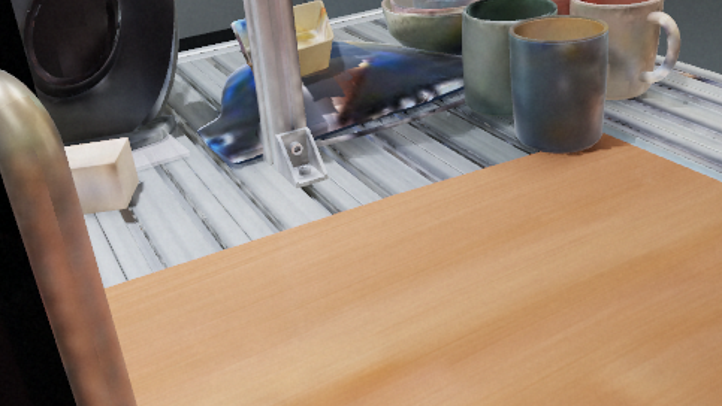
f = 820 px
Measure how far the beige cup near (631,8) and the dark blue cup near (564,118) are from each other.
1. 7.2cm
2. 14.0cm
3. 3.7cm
2. 14.0cm
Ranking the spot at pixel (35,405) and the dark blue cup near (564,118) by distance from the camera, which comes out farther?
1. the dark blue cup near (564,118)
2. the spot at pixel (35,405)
1. the dark blue cup near (564,118)
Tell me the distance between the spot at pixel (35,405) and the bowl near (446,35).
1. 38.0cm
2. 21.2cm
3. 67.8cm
3. 67.8cm
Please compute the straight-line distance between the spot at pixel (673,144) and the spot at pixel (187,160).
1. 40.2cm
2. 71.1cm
1. 40.2cm
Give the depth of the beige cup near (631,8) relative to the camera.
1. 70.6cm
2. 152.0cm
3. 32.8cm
1. 70.6cm
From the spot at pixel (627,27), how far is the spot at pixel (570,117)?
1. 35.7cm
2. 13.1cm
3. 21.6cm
2. 13.1cm
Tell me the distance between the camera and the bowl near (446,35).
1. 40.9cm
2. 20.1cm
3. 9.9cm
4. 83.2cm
4. 83.2cm
